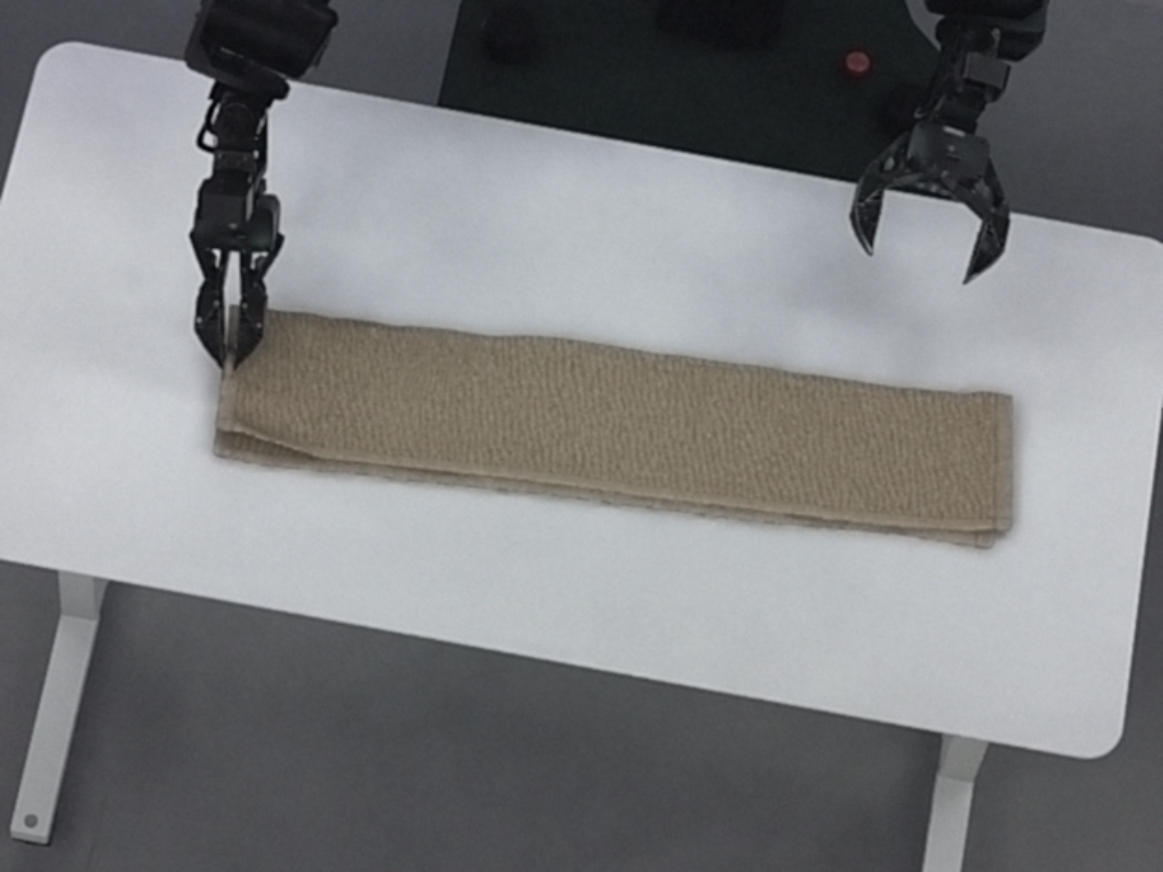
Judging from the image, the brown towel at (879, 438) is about 0.79 m long.
